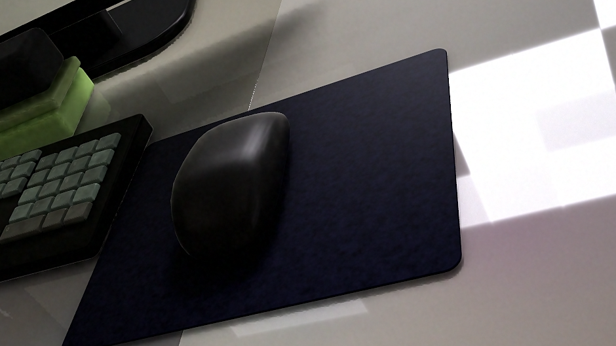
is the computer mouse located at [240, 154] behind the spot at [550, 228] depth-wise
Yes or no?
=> yes
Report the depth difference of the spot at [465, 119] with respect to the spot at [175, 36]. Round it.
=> -0.26 metres
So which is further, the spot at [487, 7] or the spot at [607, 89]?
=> the spot at [487, 7]
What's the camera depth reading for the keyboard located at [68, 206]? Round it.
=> 0.47 metres
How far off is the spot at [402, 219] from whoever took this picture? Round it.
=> 0.35 metres
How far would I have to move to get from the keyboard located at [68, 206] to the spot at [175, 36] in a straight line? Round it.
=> 0.22 metres
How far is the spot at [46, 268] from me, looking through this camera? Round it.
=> 0.45 metres
